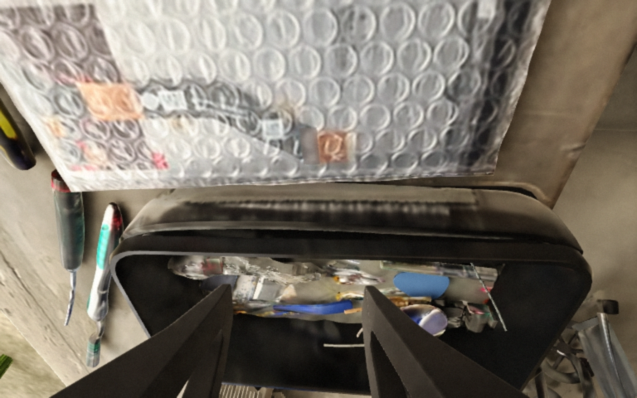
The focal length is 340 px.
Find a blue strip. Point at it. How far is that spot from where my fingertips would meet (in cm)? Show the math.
Where the fingertips would meet: at (298, 299), depth ≈ 11.6 cm
Blue strip: at (317, 308), depth ≈ 20.4 cm
Ahead = object depth - fingertip depth = 20.4 - 11.6 = 8.8 cm
Right of the fingertips ≈ 0.6 cm
Down from the fingertips ≈ 3.1 cm
Total distance = √(ahead² + right² + down²) = √(8.8² + 0.6² + 3.1²) = 9.3 cm
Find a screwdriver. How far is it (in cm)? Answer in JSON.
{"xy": [68, 215], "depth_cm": 18.2}
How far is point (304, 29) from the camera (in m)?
0.109
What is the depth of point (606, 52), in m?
0.125
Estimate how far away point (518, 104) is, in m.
0.138
